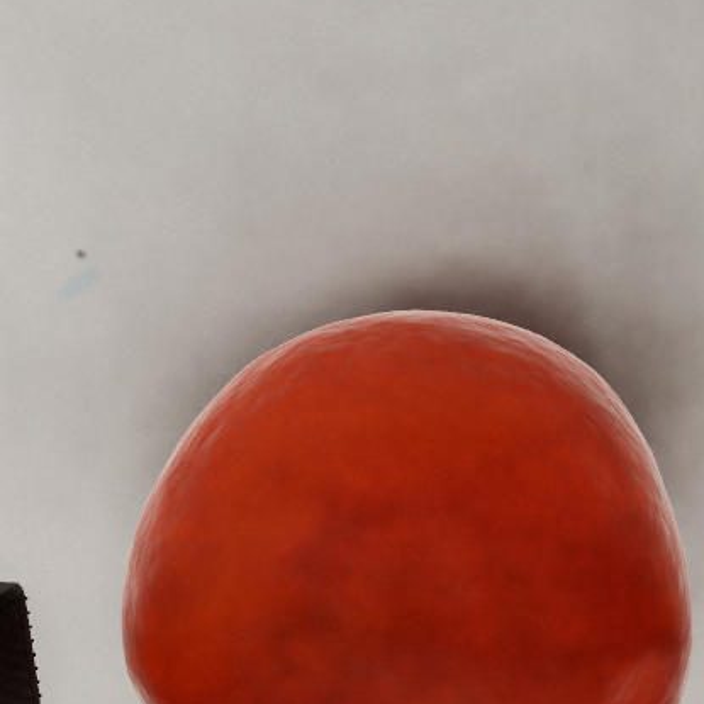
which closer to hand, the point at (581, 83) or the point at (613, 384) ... the point at (613, 384)
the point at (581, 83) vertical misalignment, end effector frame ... up by 67 millimeters
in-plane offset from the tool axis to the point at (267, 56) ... left by 21 millimeters, up by 71 millimeters
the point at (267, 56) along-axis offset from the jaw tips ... 35 millimeters
